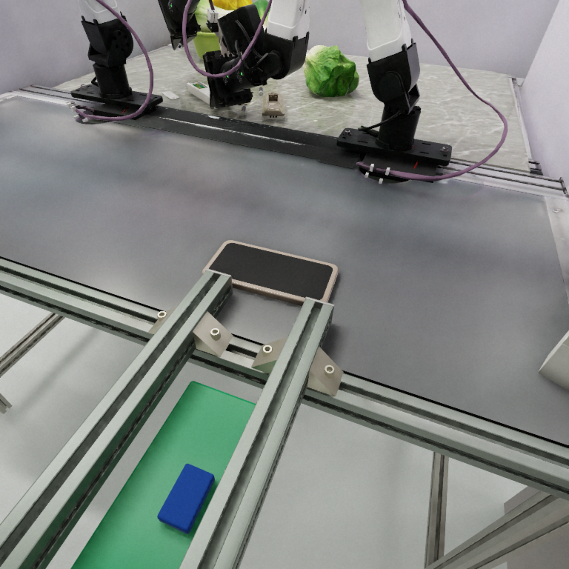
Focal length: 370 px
Prompt: Which has the lower depth value, the point at (172,183) or the beige remote control at (272,100)?
A. the beige remote control at (272,100) B. the point at (172,183)
Response: B. the point at (172,183)

Prompt: What's the 3D distance the beige remote control at (272,100) to the green leafy cabbage at (328,66)?
A. 26 centimetres B. 16 centimetres C. 43 centimetres D. 10 centimetres
Response: B. 16 centimetres

Prompt: Is the point at (289,316) in front of the green leafy cabbage at (328,66), as seen from the camera?
A. Yes B. No
Response: A. Yes

